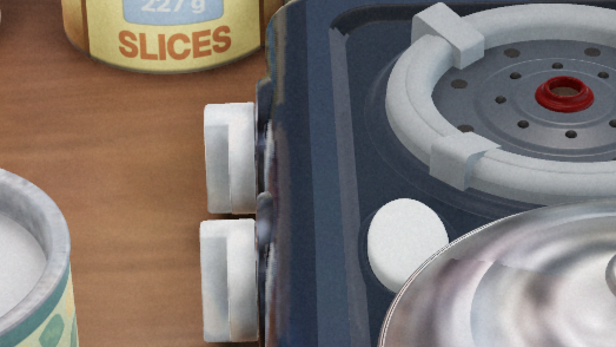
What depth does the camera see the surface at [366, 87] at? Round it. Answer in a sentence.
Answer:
It's about 43 centimetres away.
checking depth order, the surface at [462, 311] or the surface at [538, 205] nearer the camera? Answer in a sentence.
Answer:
The surface at [462, 311] is the nearer one.
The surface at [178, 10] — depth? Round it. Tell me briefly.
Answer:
Close to 50 centimetres.
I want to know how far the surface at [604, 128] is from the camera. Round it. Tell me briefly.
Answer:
About 41 centimetres from the camera.
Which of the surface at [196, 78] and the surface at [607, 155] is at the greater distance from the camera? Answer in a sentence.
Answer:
It's the surface at [196, 78].
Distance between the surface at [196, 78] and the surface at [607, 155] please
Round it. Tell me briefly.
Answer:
About 15 centimetres.
